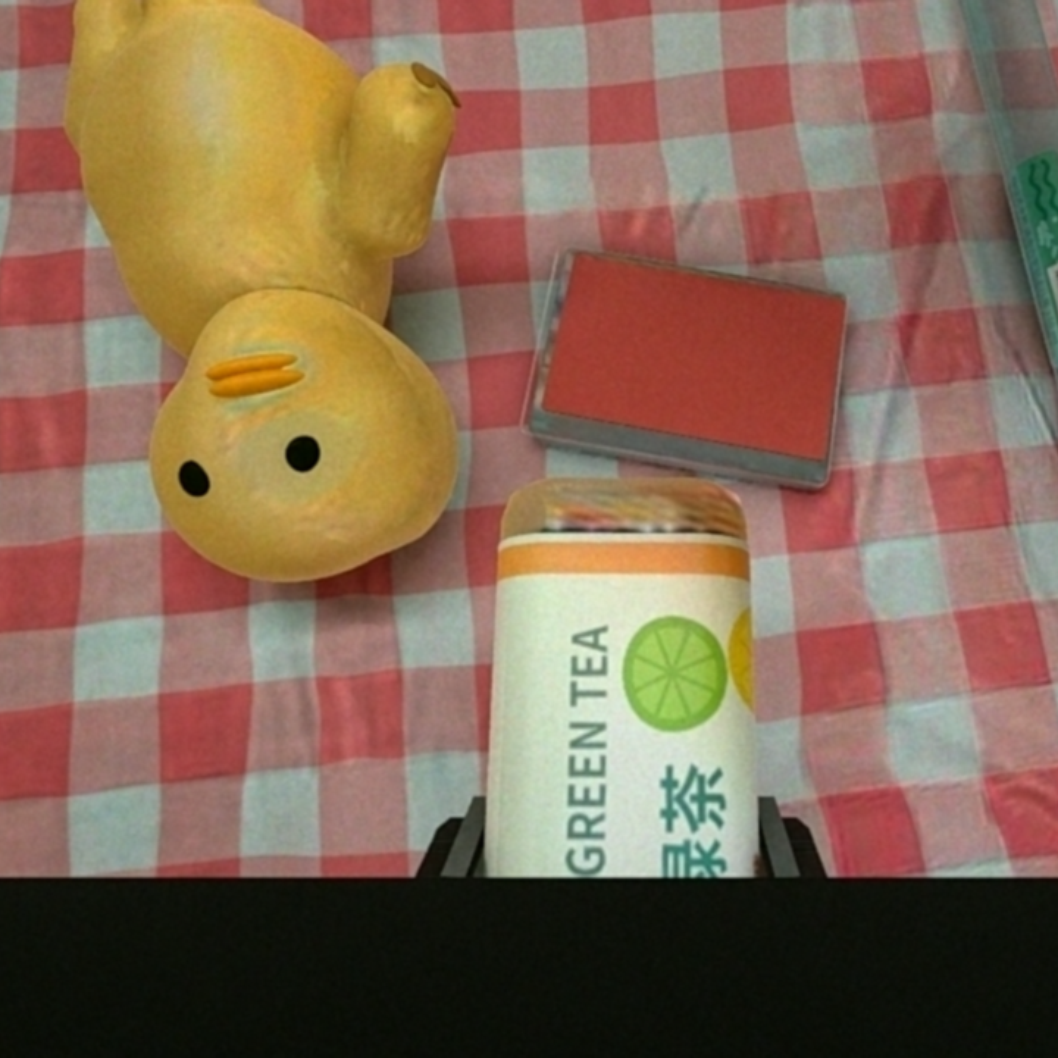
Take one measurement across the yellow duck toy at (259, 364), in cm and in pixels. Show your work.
Real span ≈ 17.5 cm
Edges: (258, 578), (263, 7)
Span in pixels = √((263 - 258)² + (578 - 7)²) = 571 px
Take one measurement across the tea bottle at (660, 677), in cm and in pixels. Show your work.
Real span ≈ 5.7 cm
Edges: (492, 677), (753, 677)
Span in pixels = 753 - 492 = 261 px
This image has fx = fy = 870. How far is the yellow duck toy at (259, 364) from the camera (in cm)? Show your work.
Distance from the camera = focal length · real span / span in pixels = 870 · 17.5 / 571 = 26.7 cm
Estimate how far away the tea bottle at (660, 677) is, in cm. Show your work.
Distance from the camera = focal length · real span / span in pixels = 870 · 5.7 / 261 = 19.0 cm
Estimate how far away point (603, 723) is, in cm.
18.2
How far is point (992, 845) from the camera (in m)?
0.32
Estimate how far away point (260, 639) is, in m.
0.34
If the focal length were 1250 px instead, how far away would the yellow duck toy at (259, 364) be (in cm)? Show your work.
Distance from the camera = focal length · real span / span in pixels = 1250 · 17.5 / 571 = 38.3 cm
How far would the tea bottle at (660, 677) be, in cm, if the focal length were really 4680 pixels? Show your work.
Distance from the camera = focal length · real span / span in pixels = 4680 · 5.7 / 261 = 102.2 cm
